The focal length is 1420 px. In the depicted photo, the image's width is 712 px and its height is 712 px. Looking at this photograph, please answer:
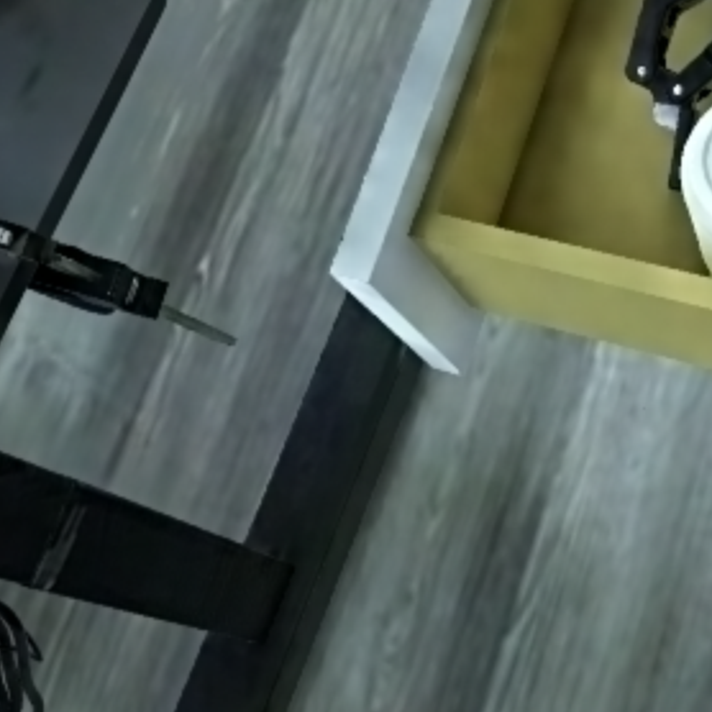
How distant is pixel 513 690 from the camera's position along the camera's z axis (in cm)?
136.2

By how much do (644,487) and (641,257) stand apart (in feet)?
2.394

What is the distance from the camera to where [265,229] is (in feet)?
5.202

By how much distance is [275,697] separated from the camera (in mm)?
1375

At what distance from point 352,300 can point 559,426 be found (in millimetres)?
243

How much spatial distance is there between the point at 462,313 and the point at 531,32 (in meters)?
0.146

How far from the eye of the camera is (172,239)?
1.622 m

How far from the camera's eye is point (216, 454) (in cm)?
153.1

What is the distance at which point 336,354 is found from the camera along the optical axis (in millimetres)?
1434

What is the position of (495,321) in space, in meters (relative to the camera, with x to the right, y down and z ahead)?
(0.144, -0.036, 1.465)

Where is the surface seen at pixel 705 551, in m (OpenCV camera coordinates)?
(0.327, 0.183, 1.333)

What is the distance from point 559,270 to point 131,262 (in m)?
1.087

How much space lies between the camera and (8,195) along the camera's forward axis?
768 millimetres

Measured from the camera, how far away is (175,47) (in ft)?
5.561

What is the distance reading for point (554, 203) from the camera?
2.284 ft

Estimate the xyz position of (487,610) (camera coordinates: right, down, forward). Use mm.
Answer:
(128, 242, 1390)
